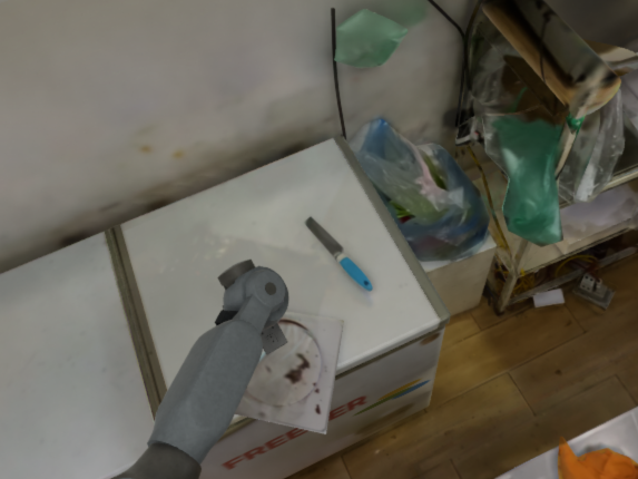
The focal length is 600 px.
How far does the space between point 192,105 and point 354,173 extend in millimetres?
406

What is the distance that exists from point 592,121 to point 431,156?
1.466ft

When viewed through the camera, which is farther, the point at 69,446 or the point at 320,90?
the point at 320,90

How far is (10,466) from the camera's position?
1.174 m

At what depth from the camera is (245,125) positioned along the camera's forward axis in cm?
138.0

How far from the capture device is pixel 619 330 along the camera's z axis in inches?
78.00

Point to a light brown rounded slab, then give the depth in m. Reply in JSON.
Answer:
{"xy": [582, 79], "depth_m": 1.074}

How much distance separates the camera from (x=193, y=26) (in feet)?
3.598

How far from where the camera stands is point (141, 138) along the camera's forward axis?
1.287 m

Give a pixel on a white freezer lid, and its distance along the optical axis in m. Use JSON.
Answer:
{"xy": [176, 314], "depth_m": 1.283}

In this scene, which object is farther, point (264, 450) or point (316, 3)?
point (264, 450)

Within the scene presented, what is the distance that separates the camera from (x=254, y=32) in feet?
3.823

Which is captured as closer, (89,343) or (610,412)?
(89,343)

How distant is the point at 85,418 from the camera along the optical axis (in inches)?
47.29

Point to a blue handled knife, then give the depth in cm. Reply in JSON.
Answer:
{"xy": [347, 266], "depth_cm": 127.9}

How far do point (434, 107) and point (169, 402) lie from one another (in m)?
1.136

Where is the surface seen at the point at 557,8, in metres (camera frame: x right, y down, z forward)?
(0.606, -0.591, 1.469)

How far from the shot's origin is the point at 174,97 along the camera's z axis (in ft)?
4.019

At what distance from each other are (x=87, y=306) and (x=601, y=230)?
1403 millimetres

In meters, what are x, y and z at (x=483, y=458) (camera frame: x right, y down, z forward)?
(0.491, 0.643, 1.851)
